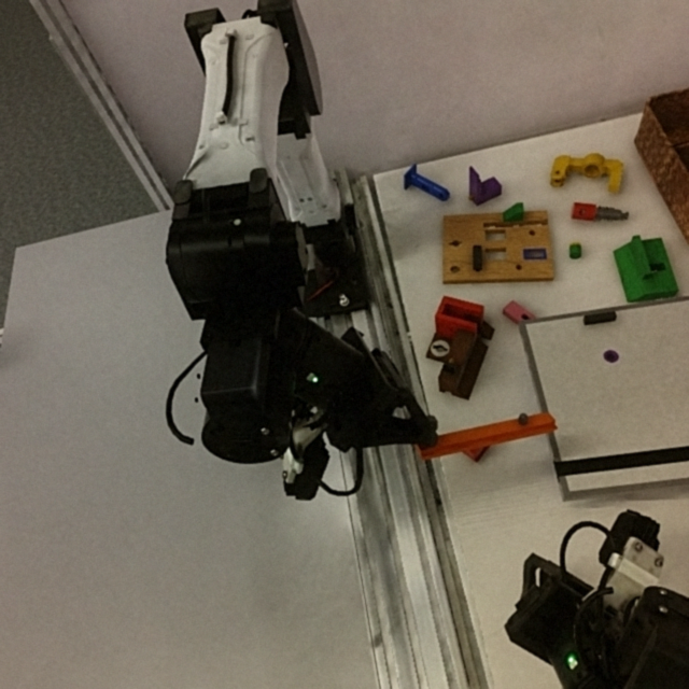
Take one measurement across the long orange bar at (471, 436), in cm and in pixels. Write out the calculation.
True span: about 13.4 cm
Edge pixels: (416, 449), (554, 418)
Apparent span = sqrt((554 - 416)^2 + (449 - 418)^2) = 141 px
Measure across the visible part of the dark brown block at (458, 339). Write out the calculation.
True span: about 12.5 cm
Edge pixels: (442, 392), (471, 302)
Apparent span = sqrt((471 - 442)^2 + (392 - 302)^2) = 95 px
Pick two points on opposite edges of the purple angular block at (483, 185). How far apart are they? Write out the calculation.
True span: about 5.1 cm
Edge pixels: (469, 185), (501, 186)
Apparent span = sqrt((501 - 469)^2 + (186 - 185)^2) = 32 px
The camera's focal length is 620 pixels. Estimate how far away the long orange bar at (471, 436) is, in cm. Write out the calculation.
Depth = focal length * true span / apparent span = 620 * 13.4 / 141 = 58.9 cm
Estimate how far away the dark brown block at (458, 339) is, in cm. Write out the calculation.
Depth = focal length * true span / apparent span = 620 * 12.5 / 95 = 81.6 cm
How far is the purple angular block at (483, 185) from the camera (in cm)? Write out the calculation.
Depth = focal length * true span / apparent span = 620 * 5.1 / 32 = 98.8 cm
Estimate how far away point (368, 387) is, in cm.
46.1
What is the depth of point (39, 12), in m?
0.76
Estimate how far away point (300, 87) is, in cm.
56.9
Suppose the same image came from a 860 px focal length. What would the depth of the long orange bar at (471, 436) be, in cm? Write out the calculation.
Depth = focal length * true span / apparent span = 860 * 13.4 / 141 = 81.7 cm
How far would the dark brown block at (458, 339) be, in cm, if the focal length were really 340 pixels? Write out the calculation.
Depth = focal length * true span / apparent span = 340 * 12.5 / 95 = 44.7 cm
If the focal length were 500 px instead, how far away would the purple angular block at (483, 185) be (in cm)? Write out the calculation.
Depth = focal length * true span / apparent span = 500 * 5.1 / 32 = 79.7 cm
